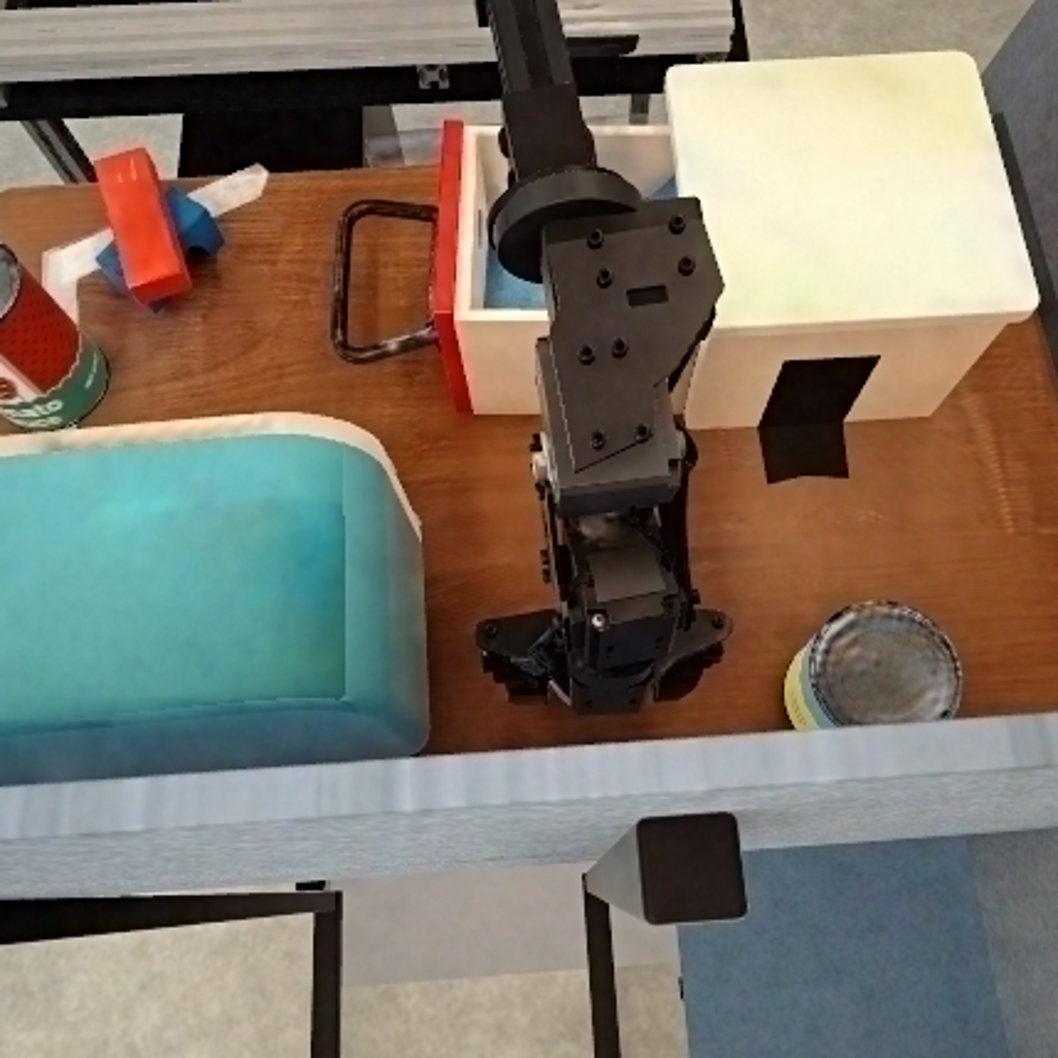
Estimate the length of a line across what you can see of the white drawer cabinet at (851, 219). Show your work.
True span ≈ 17.0 cm
Edges: (842, 57), (864, 419)
Span in pixels = √((864 − 842)² + (419 − 57)²) = 363 px
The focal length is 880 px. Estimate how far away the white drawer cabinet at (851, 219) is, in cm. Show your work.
Depth = focal length × true span ÷ span in pixels = 880 × 17.0 ÷ 363 = 41.2 cm
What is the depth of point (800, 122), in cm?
40.7
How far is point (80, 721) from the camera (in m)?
0.273
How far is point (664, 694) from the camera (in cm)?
38.1
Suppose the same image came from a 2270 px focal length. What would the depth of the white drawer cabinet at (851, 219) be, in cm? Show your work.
Depth = focal length × true span ÷ span in pixels = 2270 × 17.0 ÷ 363 = 106.3 cm
